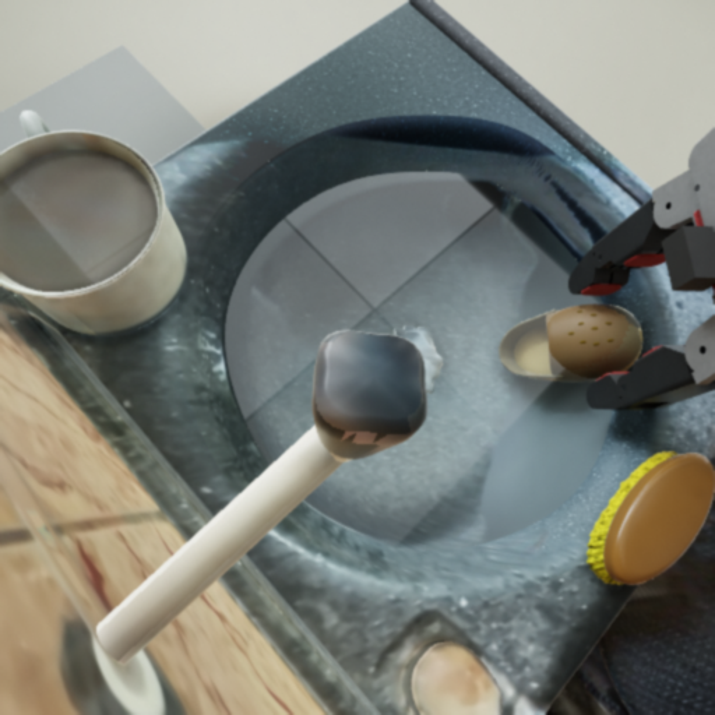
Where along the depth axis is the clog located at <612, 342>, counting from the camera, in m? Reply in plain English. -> The camera sees the clog located at <612, 342> at a depth of 0.504 m.
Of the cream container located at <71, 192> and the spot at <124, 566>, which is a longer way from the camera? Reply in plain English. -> Of the cream container located at <71, 192> and the spot at <124, 566>, the one farther from the camera is the cream container located at <71, 192>.
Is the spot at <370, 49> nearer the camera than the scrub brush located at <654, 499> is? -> No.
